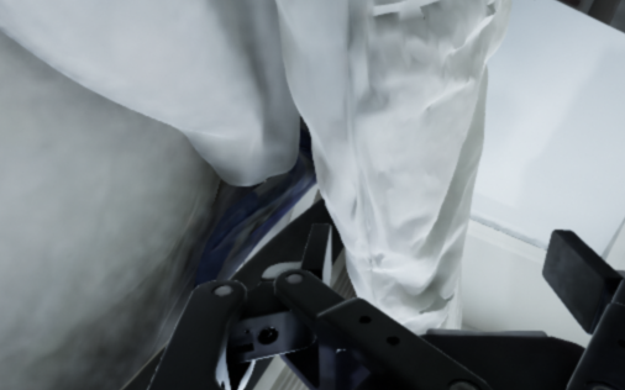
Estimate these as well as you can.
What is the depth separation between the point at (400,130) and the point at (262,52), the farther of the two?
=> Around 5.5 centimeters
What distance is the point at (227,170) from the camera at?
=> Around 32.0 centimeters
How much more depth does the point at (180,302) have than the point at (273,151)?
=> Around 13.6 centimeters
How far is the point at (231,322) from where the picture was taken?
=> Around 10.1 centimeters
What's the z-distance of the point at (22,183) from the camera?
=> Around 19.2 centimeters
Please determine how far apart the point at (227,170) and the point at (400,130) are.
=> Around 17.4 centimeters
